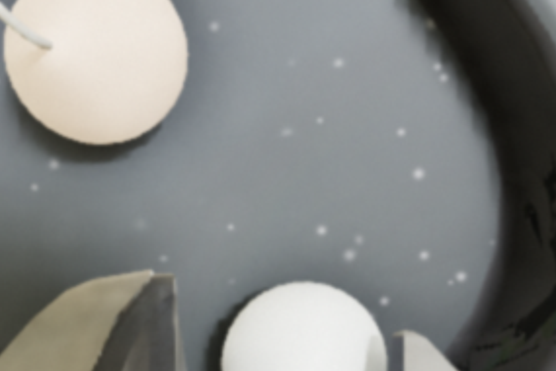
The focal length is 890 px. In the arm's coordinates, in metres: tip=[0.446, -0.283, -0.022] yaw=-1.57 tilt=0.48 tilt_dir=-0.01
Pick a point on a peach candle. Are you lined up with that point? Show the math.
Peach candle: pixel (135, 77)
Spot straight below the gripper: (299, 318)
Error right in the image ≈ -0.018 m
Error up in the image ≈ 0.038 m
Image right, in the arm's axes = (cos(yaw), sin(yaw)) = (cos(-1.57), sin(-1.57)) = (0.001, -1.000)
Image up, in the arm's axes = (-sin(yaw), cos(yaw)) = (1.000, 0.001)
Move = error right × image right + error up × image up = -0.018 × (0.001, -1.000) + 0.038 × (1.000, 0.001) = (0.038, 0.018) m
Target = tip + move = (0.446, -0.283) + (0.038, 0.018) = (0.484, -0.265) m
Distance to move = √(0.038² + 0.018²) = 0.042 m
Lined up (within 0.02 m)? 0.042 ≥ 0.02, so no
